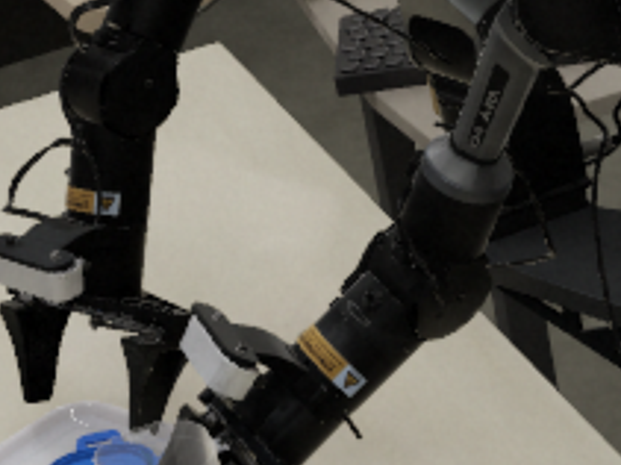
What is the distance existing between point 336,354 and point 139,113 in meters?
0.325

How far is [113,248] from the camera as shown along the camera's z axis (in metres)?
2.850

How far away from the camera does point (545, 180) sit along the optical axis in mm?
3076

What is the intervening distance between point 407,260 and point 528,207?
1.688ft

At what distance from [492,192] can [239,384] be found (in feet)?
0.629

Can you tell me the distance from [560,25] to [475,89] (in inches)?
3.87

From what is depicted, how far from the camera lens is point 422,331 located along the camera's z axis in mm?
2582

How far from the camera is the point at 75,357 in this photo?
310.3 centimetres

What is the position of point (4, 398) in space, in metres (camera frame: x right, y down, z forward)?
(-0.223, 0.121, 3.065)

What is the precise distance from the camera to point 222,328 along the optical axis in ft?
8.433

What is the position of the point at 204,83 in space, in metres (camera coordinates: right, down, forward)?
(-0.088, -0.124, 3.493)

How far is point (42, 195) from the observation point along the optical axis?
3.357m

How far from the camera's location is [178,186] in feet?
10.919

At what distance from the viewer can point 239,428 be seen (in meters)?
2.584

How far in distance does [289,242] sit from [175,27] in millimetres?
404

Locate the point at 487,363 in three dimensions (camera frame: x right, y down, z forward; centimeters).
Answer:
(12.6, 9.3, 298.6)

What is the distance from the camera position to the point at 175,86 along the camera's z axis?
2846 mm
